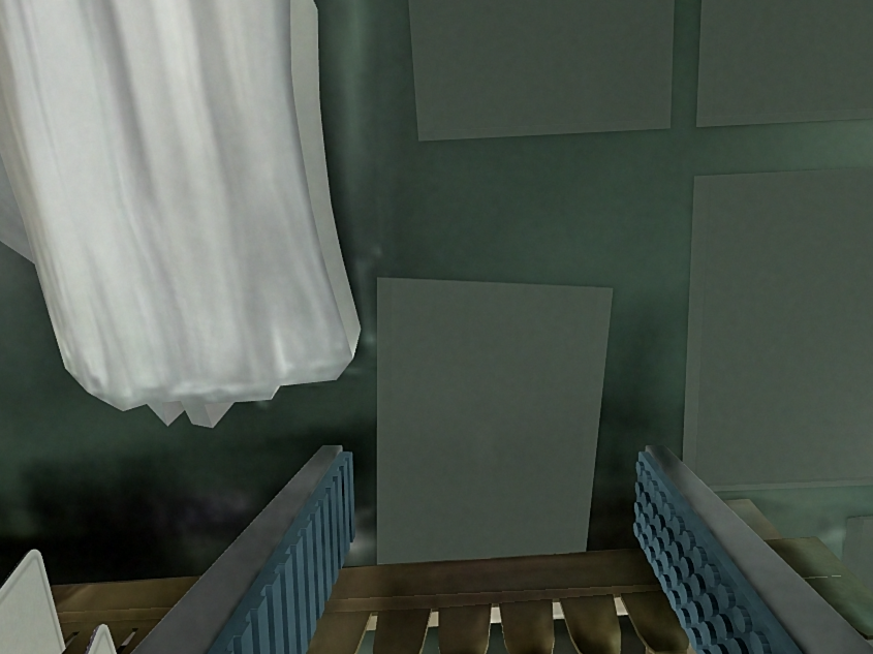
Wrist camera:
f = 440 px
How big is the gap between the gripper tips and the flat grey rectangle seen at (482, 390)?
Distance is 2.3 centimeters.
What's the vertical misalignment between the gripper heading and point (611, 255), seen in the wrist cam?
Should be 5.7 centimeters up.
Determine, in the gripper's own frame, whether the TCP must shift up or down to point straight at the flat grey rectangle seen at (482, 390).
In the gripper frame, the vertical direction toward the flat grey rectangle seen at (482, 390) is up.
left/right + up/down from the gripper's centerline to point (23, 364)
The move is 13.3 centimeters to the left and 2.7 centimeters up.
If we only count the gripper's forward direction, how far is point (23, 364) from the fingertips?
1.4 centimeters ahead.
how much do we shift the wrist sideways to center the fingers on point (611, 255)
My estimate is 3.2 centimeters to the right.
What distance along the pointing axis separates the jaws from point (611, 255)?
Estimated 1.1 centimeters.
